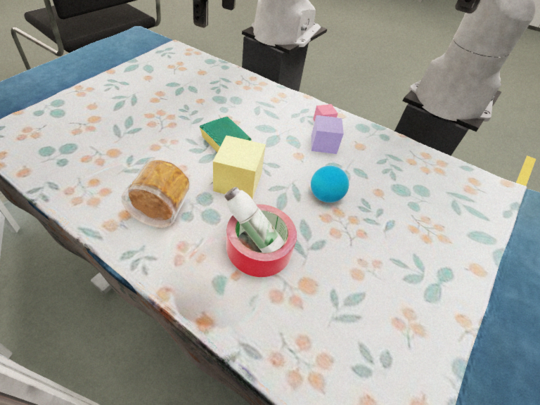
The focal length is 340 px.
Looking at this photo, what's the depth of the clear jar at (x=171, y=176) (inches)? 19.6
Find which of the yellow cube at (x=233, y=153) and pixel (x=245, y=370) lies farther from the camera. yellow cube at (x=233, y=153)
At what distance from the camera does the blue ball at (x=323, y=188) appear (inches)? 22.3
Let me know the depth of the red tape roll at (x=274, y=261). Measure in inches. 18.4
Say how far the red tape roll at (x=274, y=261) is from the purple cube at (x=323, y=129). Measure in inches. 12.0
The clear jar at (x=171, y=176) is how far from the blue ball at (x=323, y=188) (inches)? 9.5
